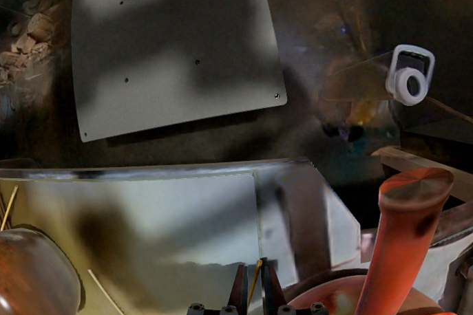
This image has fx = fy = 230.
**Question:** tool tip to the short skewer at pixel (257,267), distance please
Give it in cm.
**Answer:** approximately 0.9 cm

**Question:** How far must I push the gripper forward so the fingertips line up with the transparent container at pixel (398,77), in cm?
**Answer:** approximately 22.3 cm

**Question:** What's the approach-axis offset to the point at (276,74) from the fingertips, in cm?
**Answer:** approximately 32.2 cm

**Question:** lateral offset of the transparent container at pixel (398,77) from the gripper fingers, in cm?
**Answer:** right: 29.8 cm

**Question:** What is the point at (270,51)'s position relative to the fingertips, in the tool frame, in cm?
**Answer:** right: 3.7 cm, then up: 32.1 cm, then forward: 31.3 cm

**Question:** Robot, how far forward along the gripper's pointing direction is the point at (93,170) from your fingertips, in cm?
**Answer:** approximately 0.9 cm

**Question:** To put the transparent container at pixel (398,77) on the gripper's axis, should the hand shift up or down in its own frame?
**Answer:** up

